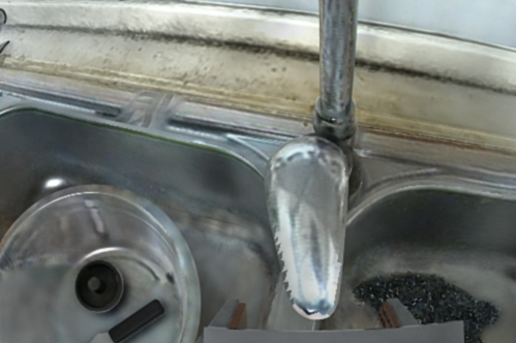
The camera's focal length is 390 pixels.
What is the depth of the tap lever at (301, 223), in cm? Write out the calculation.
Physical size ≈ 4.1 cm
Edges: (270, 221), (345, 228)
Apparent size = sqrt((345 - 270)^2 + (228 - 221)^2) = 75 px
Depth = focal length * physical size / apparent size = 390 * 4.1 / 75 = 21.3 cm
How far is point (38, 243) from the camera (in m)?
0.352
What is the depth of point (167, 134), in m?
0.334
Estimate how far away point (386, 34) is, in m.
0.346
